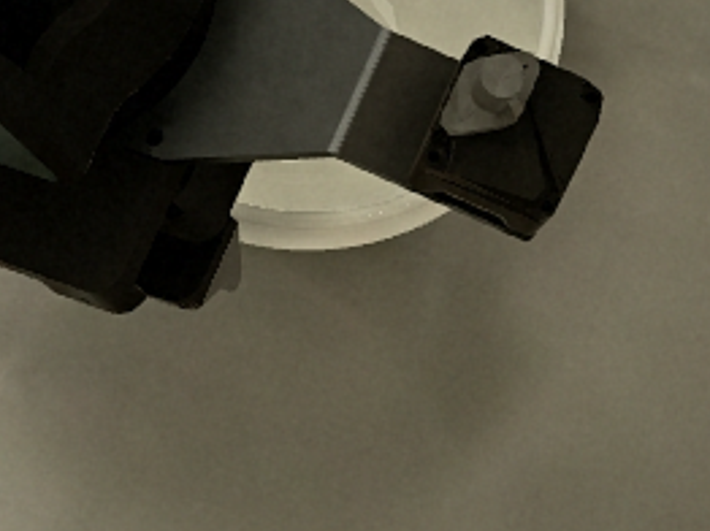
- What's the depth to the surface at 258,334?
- 60.7 cm from the camera.
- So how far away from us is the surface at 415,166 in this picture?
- About 43.6 cm.
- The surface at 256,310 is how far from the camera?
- Estimated at 60.9 cm.
